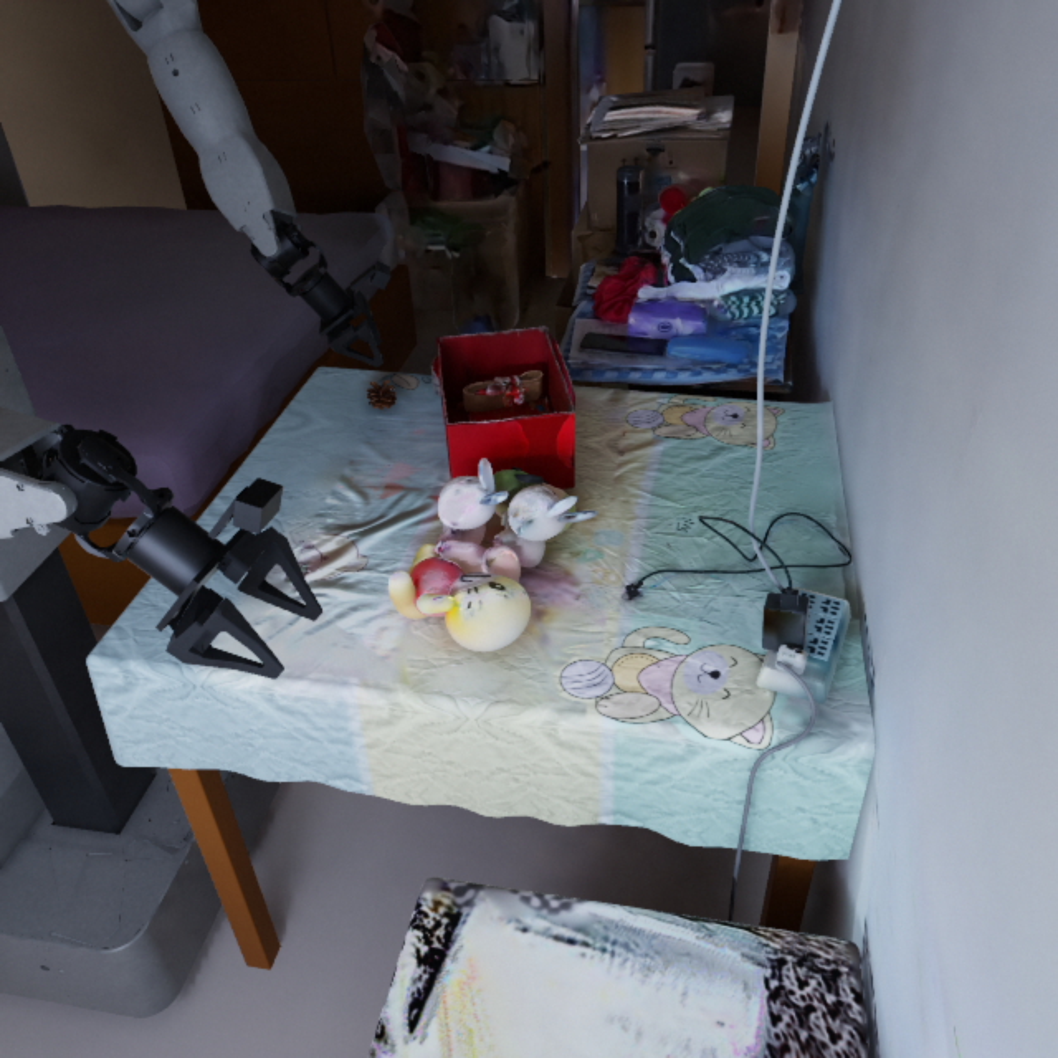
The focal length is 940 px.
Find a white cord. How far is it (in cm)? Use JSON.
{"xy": [759, 435], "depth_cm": 88.9}
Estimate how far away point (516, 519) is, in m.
1.152
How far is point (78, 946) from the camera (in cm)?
135.3
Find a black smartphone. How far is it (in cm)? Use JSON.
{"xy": [657, 349], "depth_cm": 170.6}
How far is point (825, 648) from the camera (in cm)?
103.7
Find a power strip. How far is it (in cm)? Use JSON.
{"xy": [782, 671], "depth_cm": 101.5}
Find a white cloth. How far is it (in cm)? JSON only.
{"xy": [743, 290], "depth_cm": 176.3}
